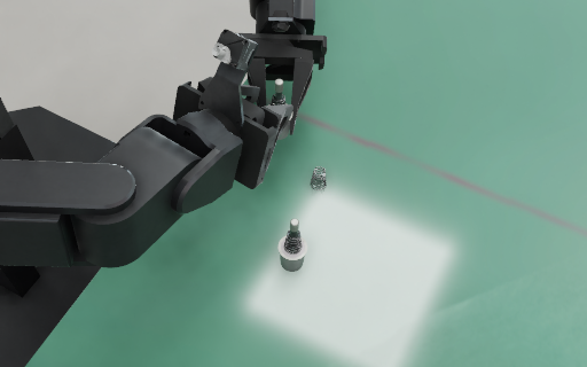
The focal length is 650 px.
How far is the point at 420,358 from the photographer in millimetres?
648

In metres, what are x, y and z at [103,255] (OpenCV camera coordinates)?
(-0.144, 0.055, 0.498)

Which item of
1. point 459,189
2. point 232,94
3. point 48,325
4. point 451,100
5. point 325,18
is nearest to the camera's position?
point 232,94

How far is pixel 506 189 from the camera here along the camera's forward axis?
766mm

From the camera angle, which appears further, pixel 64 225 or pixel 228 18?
pixel 228 18

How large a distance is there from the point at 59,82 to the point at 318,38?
1.316 meters

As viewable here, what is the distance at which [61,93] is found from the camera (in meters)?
1.802

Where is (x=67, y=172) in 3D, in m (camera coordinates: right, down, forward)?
(-0.166, -0.008, 0.480)

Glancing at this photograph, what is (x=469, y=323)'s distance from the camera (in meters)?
0.670

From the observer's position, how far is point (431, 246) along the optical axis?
2.363 feet

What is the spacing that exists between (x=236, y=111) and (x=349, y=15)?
1.357 ft

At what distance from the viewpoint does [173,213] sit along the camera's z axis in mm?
535

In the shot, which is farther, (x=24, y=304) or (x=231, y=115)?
(x=24, y=304)

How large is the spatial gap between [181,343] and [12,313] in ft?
2.212

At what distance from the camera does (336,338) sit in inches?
25.84

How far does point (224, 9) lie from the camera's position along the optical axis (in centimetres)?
201.4

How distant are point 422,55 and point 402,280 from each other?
13.38 inches
